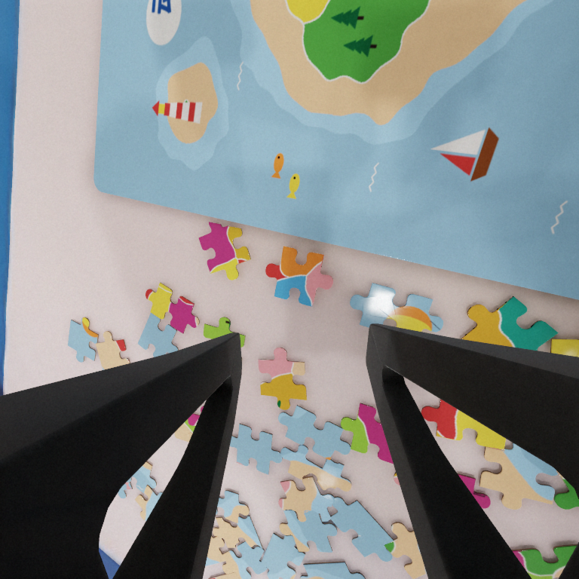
What left/right and up/down correction puts pixel x=235, y=544 dead ahead of the jaws?
Answer:
Shift 0.041 meters left and 0.175 meters down.
What left/right and up/down correction puts pixel x=267, y=505 dead ahead of the jaws?
Answer:
Shift 0.019 meters left and 0.138 meters down.
What left/right and up/down correction puts pixel x=433, y=249 dead ahead of the jaws?
Answer:
Shift 0.057 meters right and 0.023 meters up.
What forward distance along the gripper's axis separates the fingertips from pixel x=235, y=544?
Answer:
About 0.039 meters along the axis.
What advance is still needed to bring the fingertips level with pixel x=433, y=249?
Answer:
Approximately 0.040 meters.
Could you estimate how far pixel x=267, y=505 is from the camera?
Answer:
Roughly 0.171 meters.
